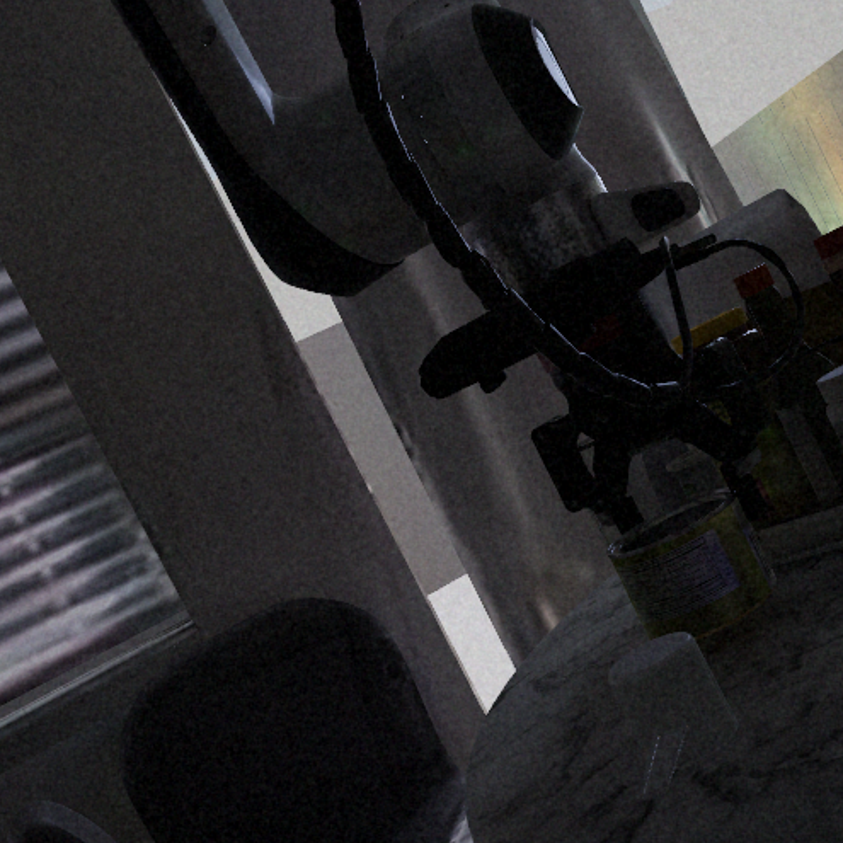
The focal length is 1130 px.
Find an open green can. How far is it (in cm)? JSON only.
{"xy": [719, 562], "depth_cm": 63.1}
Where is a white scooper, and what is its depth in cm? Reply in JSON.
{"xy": [682, 700], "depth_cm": 50.6}
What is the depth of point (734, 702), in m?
0.56
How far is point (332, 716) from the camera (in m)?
1.67
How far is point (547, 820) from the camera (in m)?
0.53
